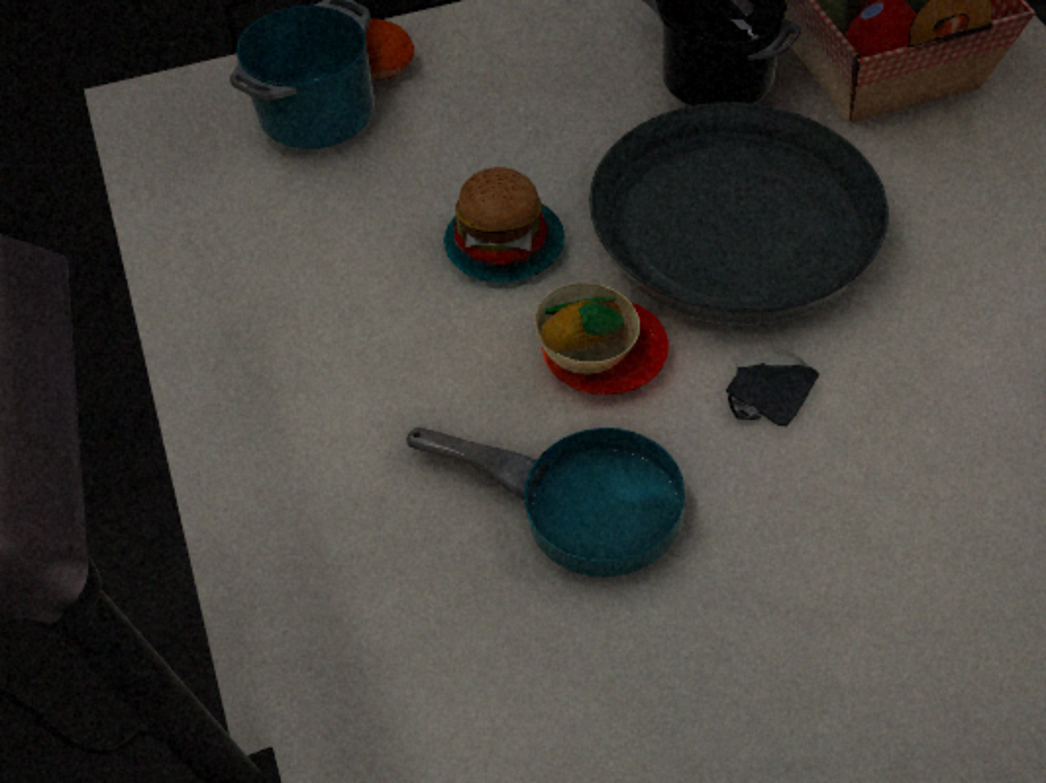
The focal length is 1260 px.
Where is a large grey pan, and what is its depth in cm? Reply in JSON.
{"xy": [662, 207], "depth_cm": 109.3}
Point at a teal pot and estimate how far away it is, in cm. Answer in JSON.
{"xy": [303, 89], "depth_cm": 108.7}
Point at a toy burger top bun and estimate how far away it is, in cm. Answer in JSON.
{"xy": [487, 199], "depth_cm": 101.5}
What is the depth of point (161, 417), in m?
0.966
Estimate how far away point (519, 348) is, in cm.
100.6
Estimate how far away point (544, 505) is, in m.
0.912
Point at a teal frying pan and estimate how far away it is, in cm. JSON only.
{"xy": [603, 517], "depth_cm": 90.4}
